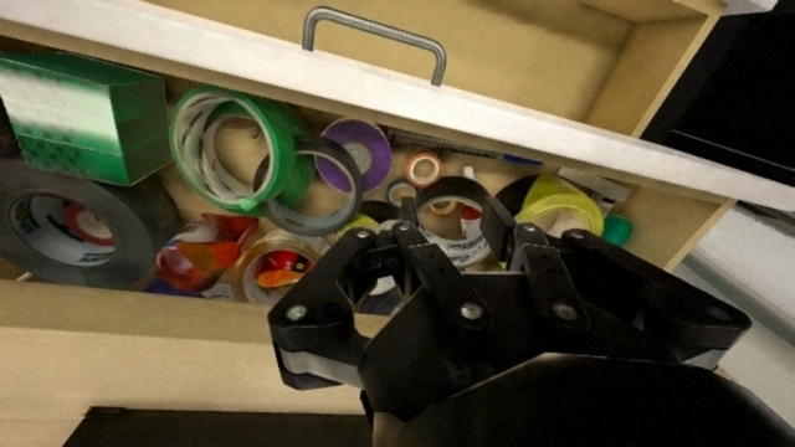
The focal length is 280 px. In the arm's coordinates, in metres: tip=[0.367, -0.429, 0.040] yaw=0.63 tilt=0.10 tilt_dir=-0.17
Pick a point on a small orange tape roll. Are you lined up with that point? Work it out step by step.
Small orange tape roll: pixel (426, 155)
Going straight down, the gripper lands at: (415, 146)
Offset right in the image ~ 0.009 m
Offset up in the image ~ -0.006 m
Image right, in the arm's axes = (cos(yaw), sin(yaw)) = (cos(0.63), sin(0.63)) = (0.808, 0.589)
Image up, in the arm's axes = (-sin(yaw), cos(yaw)) = (-0.589, 0.808)
Move = offset right * image right + offset up * image up = 0.009 * (0.808, 0.589) + (-0.006) * (-0.589, 0.808) = (0.011, 0.000) m
Target = tip + move = (0.367, -0.429) + (0.011, 0.000) = (0.378, -0.429) m
Length of the move = sqrt(0.011**2 + 0.000**2) = 0.011 m
Lined up (within 0.02 m)? 0.011 < 0.02, so yes
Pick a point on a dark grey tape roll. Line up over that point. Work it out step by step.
Dark grey tape roll: pixel (317, 144)
Going straight down, the gripper lands at: (415, 146)
Offset right in the image ~ -0.090 m
Offset up in the image ~ 0.016 m
Image right, in the arm's axes = (cos(yaw), sin(yaw)) = (cos(0.63), sin(0.63)) = (0.808, 0.589)
Image up, in the arm's axes = (-sin(yaw), cos(yaw)) = (-0.589, 0.808)
Move = offset right * image right + offset up * image up = -0.090 * (0.808, 0.589) + 0.016 * (-0.589, 0.808) = (-0.082, -0.040) m
Target = tip + move = (0.367, -0.429) + (-0.082, -0.040) = (0.285, -0.469) m
Length of the move = sqrt((-0.082)**2 + (-0.040)**2) = 0.091 m
Lined up before the move (within 0.02 m)? 0.091 >= 0.02, so no
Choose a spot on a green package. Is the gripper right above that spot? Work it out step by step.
Green package: pixel (70, 129)
Going straight down, the gripper lands at: (415, 146)
Offset right in the image ~ -0.258 m
Offset up in the image ~ 0.032 m
Image right, in the arm's axes = (cos(yaw), sin(yaw)) = (cos(0.63), sin(0.63)) = (0.808, 0.589)
Image up, in the arm's axes = (-sin(yaw), cos(yaw)) = (-0.589, 0.808)
Move = offset right * image right + offset up * image up = -0.258 * (0.808, 0.589) + 0.032 * (-0.589, 0.808) = (-0.227, -0.126) m
Target = tip + move = (0.367, -0.429) + (-0.227, -0.126) = (0.140, -0.555) m
Length of the move = sqrt((-0.227)**2 + (-0.126)**2) = 0.260 m
Lined up (within 0.02 m)? 0.260 >= 0.02, so no
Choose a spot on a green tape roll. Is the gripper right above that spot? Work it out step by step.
Green tape roll: pixel (195, 167)
Going straight down, the gripper lands at: (415, 146)
Offset right in the image ~ -0.190 m
Offset up in the image ~ 0.000 m
Image right, in the arm's axes = (cos(yaw), sin(yaw)) = (cos(0.63), sin(0.63)) = (0.808, 0.589)
Image up, in the arm's axes = (-sin(yaw), cos(yaw)) = (-0.589, 0.808)
Move = offset right * image right + offset up * image up = -0.190 * (0.808, 0.589) + 0.000 * (-0.589, 0.808) = (-0.154, -0.112) m
Target = tip + move = (0.367, -0.429) + (-0.154, -0.112) = (0.213, -0.541) m
Length of the move = sqrt((-0.154)**2 + (-0.112)**2) = 0.190 m
Lined up (within 0.02 m)? 0.190 >= 0.02, so no
